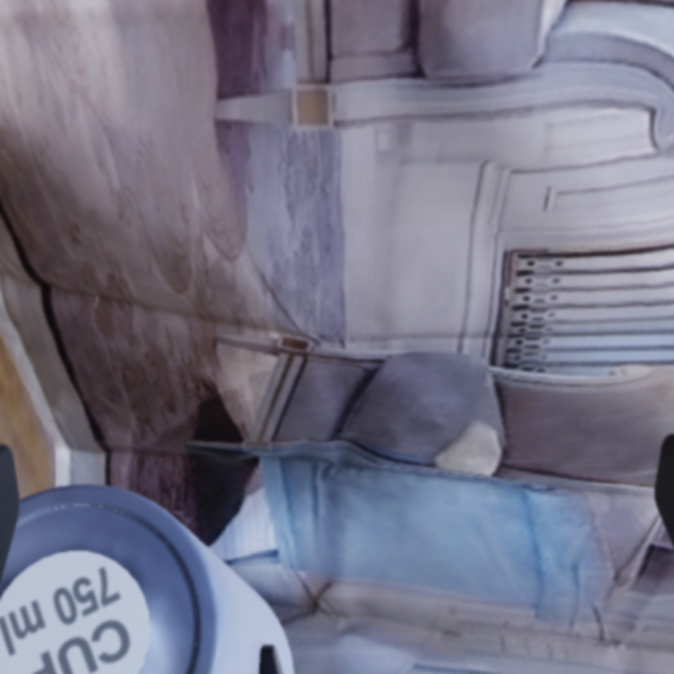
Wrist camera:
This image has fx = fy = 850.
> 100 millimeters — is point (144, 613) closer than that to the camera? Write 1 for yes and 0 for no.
0
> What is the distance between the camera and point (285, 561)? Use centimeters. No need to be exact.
around 94 centimeters
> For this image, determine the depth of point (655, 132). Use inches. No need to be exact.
around 22 inches
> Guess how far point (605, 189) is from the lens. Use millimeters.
around 561 millimeters
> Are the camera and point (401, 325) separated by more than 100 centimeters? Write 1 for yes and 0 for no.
0
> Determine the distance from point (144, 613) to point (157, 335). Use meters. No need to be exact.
around 0.48 meters
